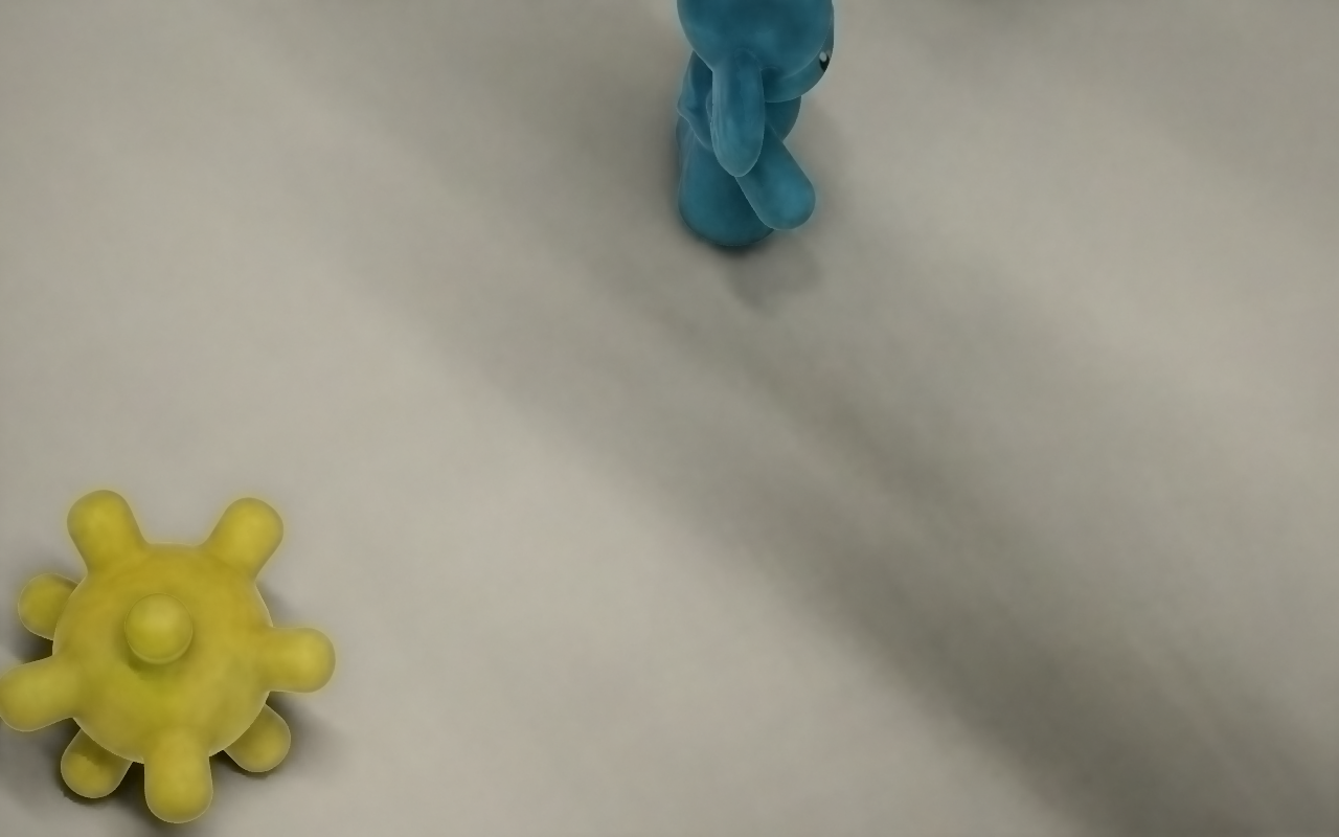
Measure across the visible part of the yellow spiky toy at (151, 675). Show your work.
True span ≈ 7.8 cm
Edges: (82, 795), (256, 498)
Span in pixels = √((256 - 82)² + (795 - 498)²) = 344 px
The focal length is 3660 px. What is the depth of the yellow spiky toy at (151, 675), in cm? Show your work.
Depth = focal length · true span / span in pixels = 3660 · 7.8 / 344 = 83.0 cm
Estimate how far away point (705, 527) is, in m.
0.875
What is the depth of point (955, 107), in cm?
94.0
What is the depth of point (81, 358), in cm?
88.9
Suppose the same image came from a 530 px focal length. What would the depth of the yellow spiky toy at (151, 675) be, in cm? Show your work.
Depth = focal length · true span / span in pixels = 530 · 7.8 / 344 = 12.0 cm
